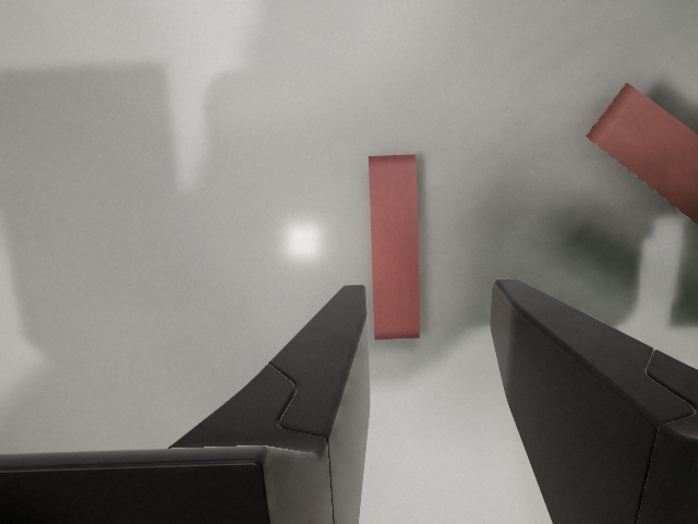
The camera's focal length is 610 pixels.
### What is the distance between pixel (291, 19) and pixel (431, 465), measured point to point? I need it in mm. Return JSON.
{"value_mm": 115}

### I'm trying to figure out if pixel (431, 465) or pixel (199, 153) is closer to the camera. Which? Return JSON.
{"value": "pixel (199, 153)"}

### is pixel (444, 250) nearer to camera compared to pixel (303, 400)
Return JSON.
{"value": false}

### What is the distance between the camera and pixel (89, 3)? I need it in mm. Return JSON.
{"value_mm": 130}

### distance from camera to pixel (291, 19)? I need it in mm. Return JSON.
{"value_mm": 132}

### Roughly how far is pixel (181, 258) from pixel (444, 250) in the actual scene? I need it in mm. Return JSON.
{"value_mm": 62}

